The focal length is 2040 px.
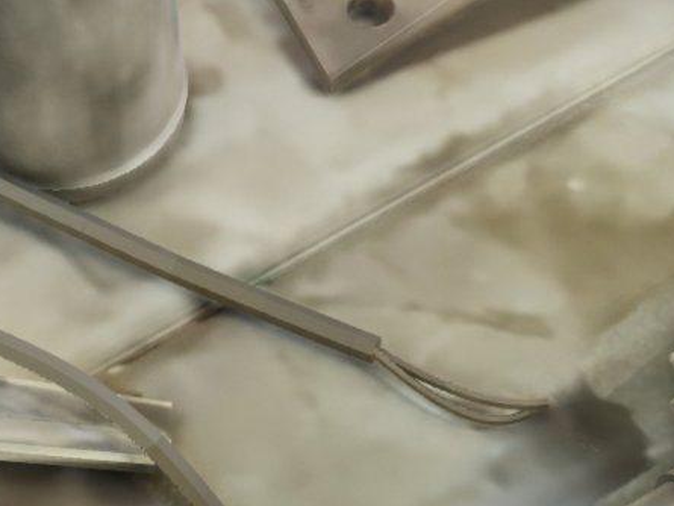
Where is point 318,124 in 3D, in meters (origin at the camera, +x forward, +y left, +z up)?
(0.762, 0.007, 0.048)

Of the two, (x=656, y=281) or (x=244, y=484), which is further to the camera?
(x=656, y=281)

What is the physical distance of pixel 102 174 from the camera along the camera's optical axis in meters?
0.730

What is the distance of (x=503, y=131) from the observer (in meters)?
0.761

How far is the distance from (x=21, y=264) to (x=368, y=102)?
0.474 feet

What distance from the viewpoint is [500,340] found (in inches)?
27.96

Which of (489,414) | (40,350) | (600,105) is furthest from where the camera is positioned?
(600,105)

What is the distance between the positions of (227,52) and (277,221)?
81 millimetres

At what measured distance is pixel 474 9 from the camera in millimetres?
794

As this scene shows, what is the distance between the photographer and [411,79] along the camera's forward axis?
2.541ft

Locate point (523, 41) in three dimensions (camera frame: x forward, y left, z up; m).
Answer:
(0.785, -0.071, 0.081)

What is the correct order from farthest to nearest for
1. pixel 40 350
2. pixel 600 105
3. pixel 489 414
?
pixel 600 105
pixel 489 414
pixel 40 350

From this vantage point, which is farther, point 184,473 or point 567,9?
point 567,9

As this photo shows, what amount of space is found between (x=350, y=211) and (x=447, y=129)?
0.171ft

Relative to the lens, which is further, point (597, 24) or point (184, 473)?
point (597, 24)

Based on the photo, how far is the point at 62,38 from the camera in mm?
665

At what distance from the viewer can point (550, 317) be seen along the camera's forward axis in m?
0.716

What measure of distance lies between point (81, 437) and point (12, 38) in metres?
0.132

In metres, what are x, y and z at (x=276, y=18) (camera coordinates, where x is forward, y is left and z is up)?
(0.790, 0.023, 0.090)

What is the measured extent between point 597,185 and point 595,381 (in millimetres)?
83

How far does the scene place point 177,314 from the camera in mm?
715

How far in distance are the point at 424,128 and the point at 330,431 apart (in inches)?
5.25

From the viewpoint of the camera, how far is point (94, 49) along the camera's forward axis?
675 millimetres
